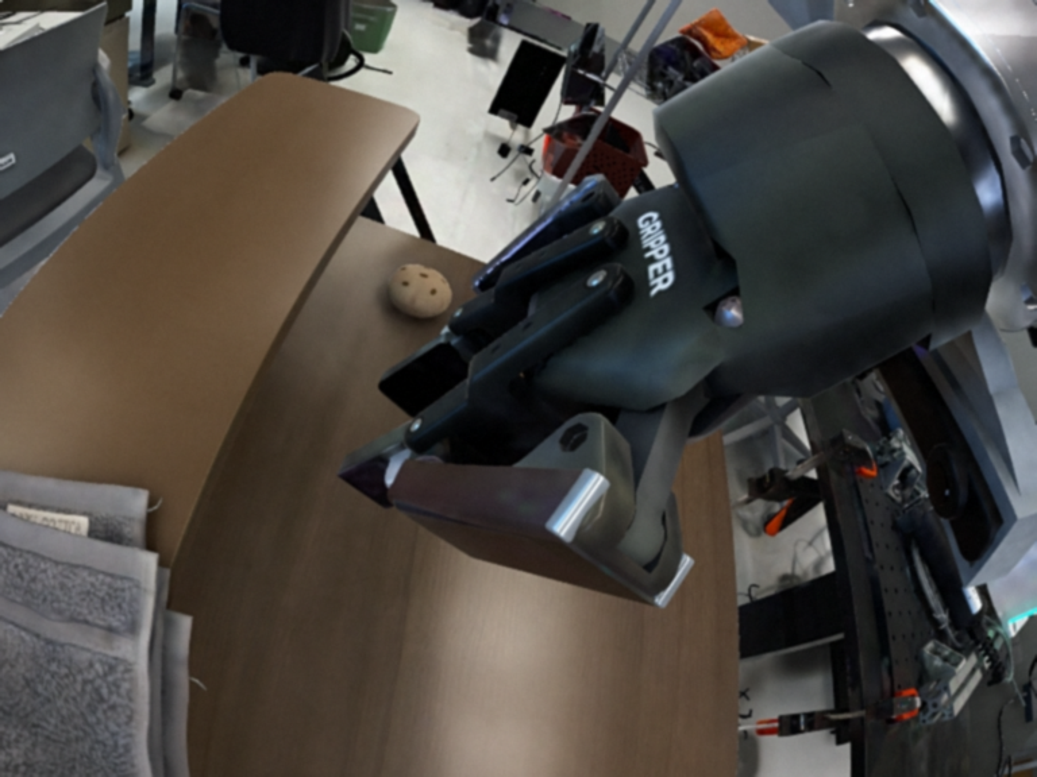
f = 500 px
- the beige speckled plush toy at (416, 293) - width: 55 millimeters.
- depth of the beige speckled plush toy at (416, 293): 391 millimeters.
